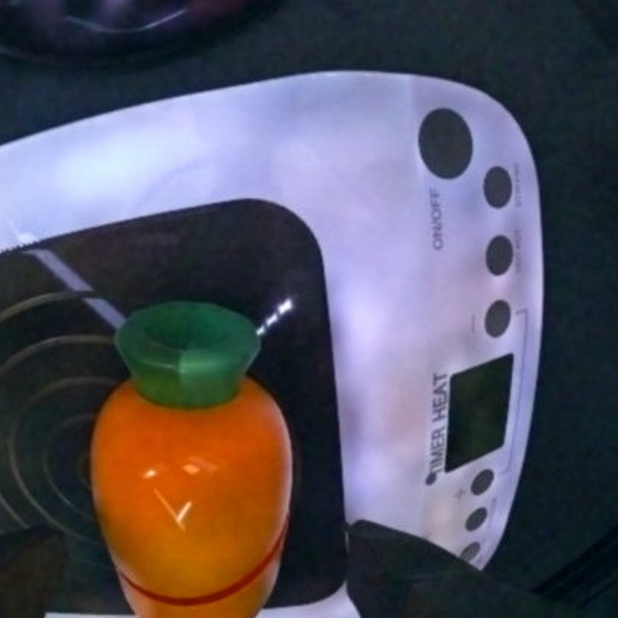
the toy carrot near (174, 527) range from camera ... 68mm.
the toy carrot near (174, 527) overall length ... 50mm.
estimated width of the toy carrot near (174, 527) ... 32mm.
